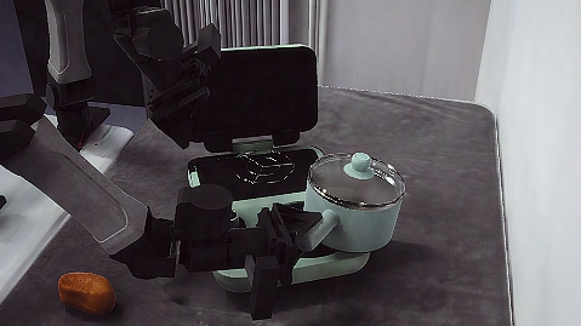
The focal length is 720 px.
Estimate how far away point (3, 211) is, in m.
1.260
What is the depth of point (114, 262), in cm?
118.6
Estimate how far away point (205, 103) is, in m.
1.327
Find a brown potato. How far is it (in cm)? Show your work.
Location: (81, 286)
Edges: (59, 293), (115, 293)
Apparent size = 115 − 59 = 56 px
True size ≈ 8.1 cm
Depth = focal length × true size ÷ apparent size = 720 × 8.1 ÷ 56 = 104.1 cm
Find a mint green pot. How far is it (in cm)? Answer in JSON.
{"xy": [341, 232], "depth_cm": 112.3}
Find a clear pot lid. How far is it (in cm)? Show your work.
Location: (335, 172)
Edges: (310, 179), (403, 179)
Apparent size = 403 − 310 = 93 px
True size ≈ 15.7 cm
Depth = focal length × true size ÷ apparent size = 720 × 15.7 ÷ 93 = 121.5 cm
